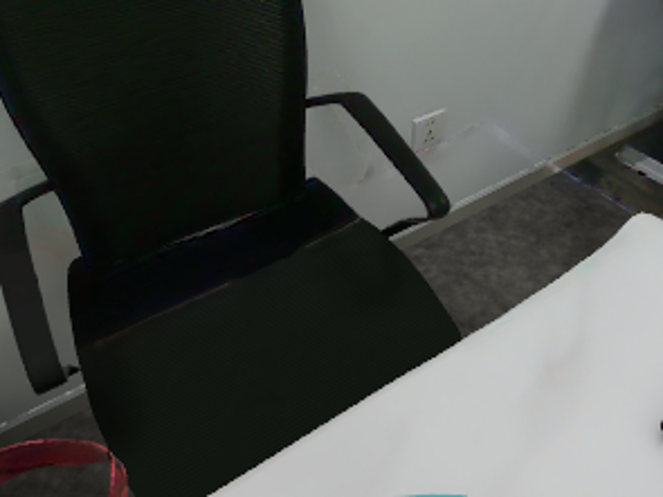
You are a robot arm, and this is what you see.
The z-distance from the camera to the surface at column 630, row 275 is 67 cm.
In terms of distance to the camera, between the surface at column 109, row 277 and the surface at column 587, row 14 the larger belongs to the surface at column 587, row 14.
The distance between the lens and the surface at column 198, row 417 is 91 cm.
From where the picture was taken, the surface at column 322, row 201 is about 122 cm away.
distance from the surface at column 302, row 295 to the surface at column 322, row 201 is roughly 23 cm
